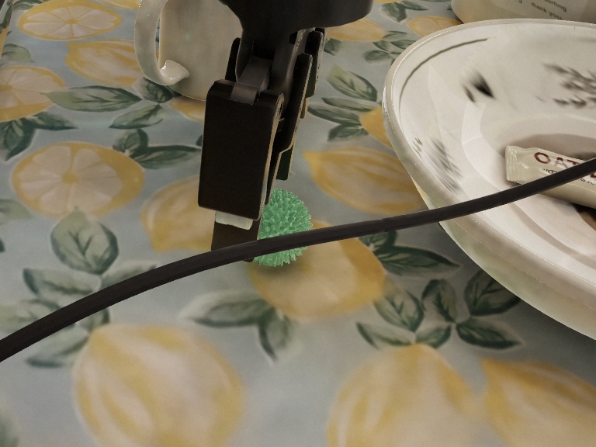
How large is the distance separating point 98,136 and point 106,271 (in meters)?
0.131

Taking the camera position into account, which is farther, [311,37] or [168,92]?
[168,92]

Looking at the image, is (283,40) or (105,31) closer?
(283,40)

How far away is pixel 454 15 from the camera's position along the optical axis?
0.750 metres

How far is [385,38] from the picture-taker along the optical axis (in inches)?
26.94

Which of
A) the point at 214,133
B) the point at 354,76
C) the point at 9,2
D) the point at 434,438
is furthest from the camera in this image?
the point at 9,2

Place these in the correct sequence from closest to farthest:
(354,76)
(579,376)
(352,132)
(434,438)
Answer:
(434,438)
(579,376)
(352,132)
(354,76)

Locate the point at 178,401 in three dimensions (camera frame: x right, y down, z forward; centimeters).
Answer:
(-5.2, 7.7, 34.0)

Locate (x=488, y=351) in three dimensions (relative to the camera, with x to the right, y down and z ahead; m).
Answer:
(0.094, 0.063, 0.387)

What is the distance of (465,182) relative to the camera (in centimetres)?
46.6

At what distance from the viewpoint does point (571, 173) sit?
8.49 inches

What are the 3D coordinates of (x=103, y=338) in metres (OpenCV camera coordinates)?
(-0.090, 0.053, 0.363)

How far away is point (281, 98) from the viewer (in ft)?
0.998

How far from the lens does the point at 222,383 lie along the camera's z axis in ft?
1.152

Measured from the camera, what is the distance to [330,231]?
0.664 ft

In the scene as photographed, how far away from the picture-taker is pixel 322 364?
0.368 m

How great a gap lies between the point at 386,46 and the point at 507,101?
0.517 ft

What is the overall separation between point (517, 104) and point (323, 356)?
0.886ft

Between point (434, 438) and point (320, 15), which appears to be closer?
point (320, 15)

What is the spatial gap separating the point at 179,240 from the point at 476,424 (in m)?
0.182

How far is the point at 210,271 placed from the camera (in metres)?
0.411

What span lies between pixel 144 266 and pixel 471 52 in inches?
11.01

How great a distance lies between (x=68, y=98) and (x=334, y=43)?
23.9 centimetres
